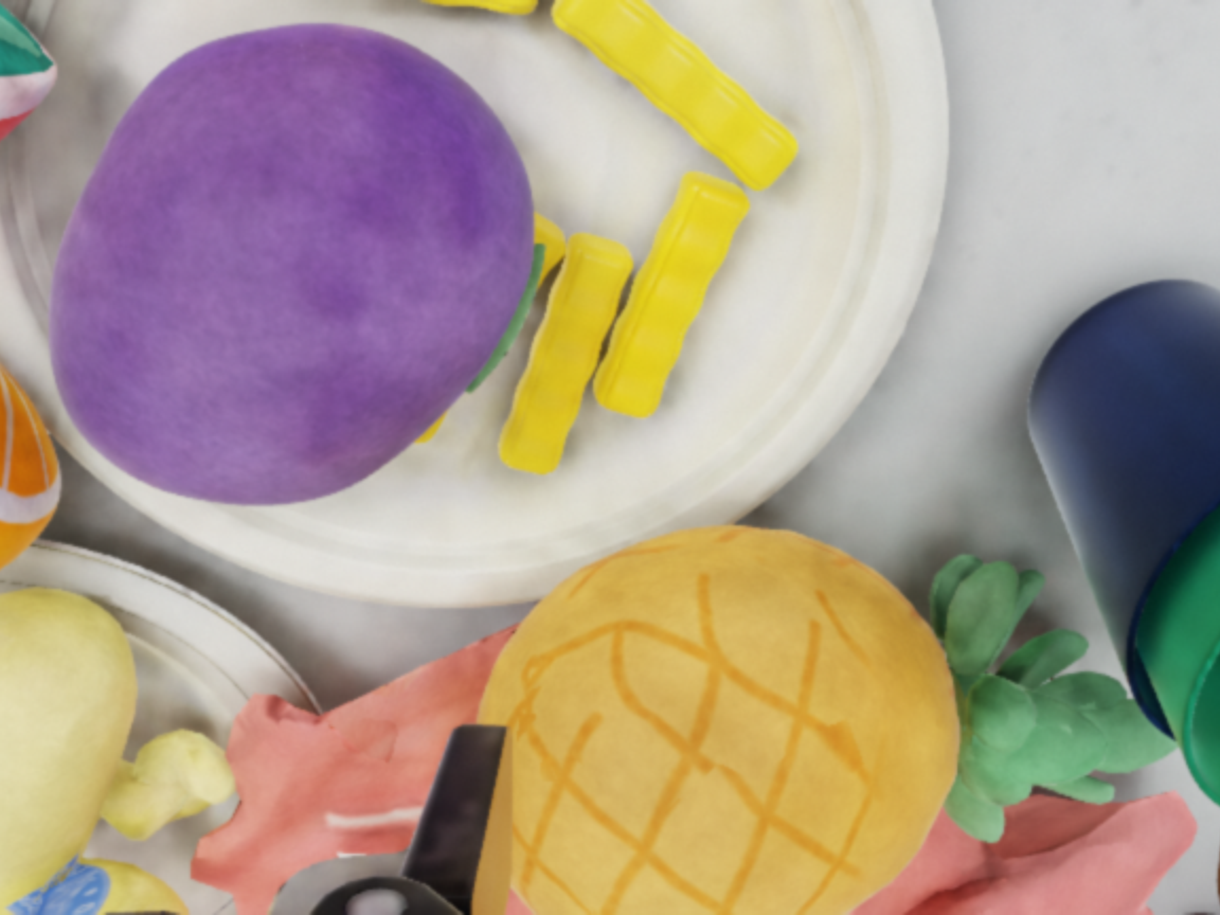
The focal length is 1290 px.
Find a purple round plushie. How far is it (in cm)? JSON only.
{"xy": [301, 234], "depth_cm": 18.4}
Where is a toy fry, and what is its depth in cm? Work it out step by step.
Location: (636, 371)
Endpoints: (614, 410), (721, 180)
Apparent size = √((721 − 614)² + (410 − 180)²) = 254 px
True size ≈ 5.1 cm
Distance = focal length × true size / apparent size = 1290 × 5.1 / 254 = 25.9 cm
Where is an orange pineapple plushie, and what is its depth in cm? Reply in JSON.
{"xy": [841, 731], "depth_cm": 23.2}
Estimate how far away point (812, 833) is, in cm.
23.1
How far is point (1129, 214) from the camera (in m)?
0.273
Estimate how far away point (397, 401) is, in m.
0.201
